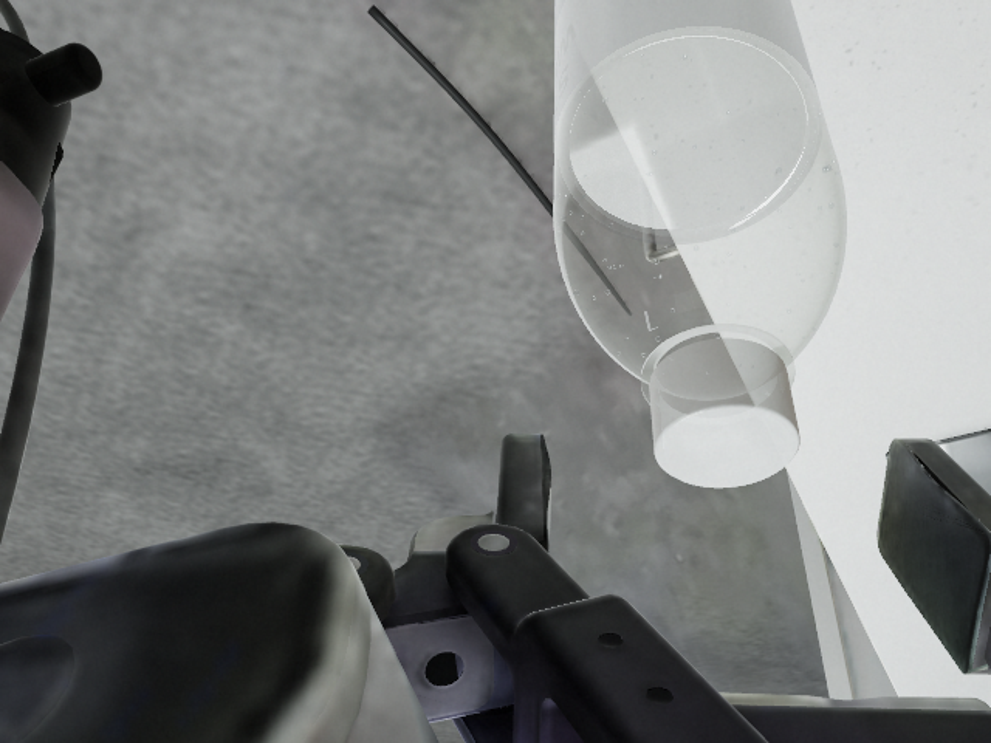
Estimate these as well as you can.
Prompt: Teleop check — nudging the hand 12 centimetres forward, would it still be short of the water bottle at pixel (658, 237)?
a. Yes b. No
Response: b

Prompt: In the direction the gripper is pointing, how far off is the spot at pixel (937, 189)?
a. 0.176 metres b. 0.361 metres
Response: b

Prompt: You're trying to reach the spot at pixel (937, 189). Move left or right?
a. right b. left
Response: a

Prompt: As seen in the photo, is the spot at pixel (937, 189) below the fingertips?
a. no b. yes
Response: a

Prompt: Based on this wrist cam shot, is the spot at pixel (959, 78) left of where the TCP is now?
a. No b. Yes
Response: a

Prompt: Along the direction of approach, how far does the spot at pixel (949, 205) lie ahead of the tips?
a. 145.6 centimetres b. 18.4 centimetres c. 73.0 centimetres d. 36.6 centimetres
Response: d

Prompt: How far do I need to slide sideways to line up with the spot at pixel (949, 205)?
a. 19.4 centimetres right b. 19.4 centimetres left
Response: a

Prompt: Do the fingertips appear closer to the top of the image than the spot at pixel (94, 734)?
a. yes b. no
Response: a

